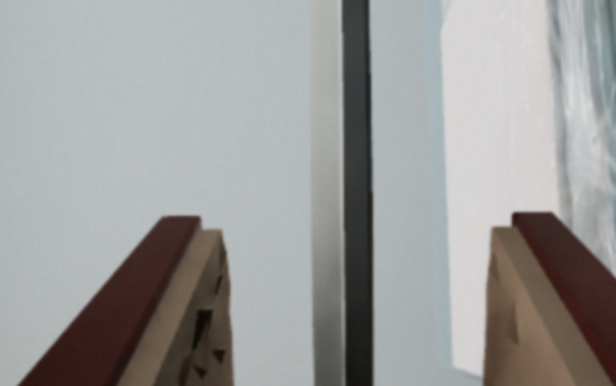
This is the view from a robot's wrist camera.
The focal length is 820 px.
### So how far away from us is the spot at [516, 247] in this picture? Measure in mm.
about 63 millimetres

### So how far away from us is the spot at [337, 319] in this picture? Measure in mm.
about 74 millimetres

### So how far away from us is the spot at [593, 163] in this picture? Measure in mm.
about 298 millimetres

### So how far away from us is the spot at [531, 64] in this picture? Measure in mm.
about 368 millimetres

### So how far away from us is the spot at [505, 176] in this picture? Measure in mm.
about 435 millimetres

### So how far away from us is the spot at [346, 21] in this picture? Measure in mm.
about 71 millimetres

### Tell me the distance from the viewpoint to the spot at [498, 308]. Measure in mm.
about 63 millimetres

### Between the spot at [505, 176] and the spot at [337, 319], how far is it? Measure in mm.
about 376 millimetres

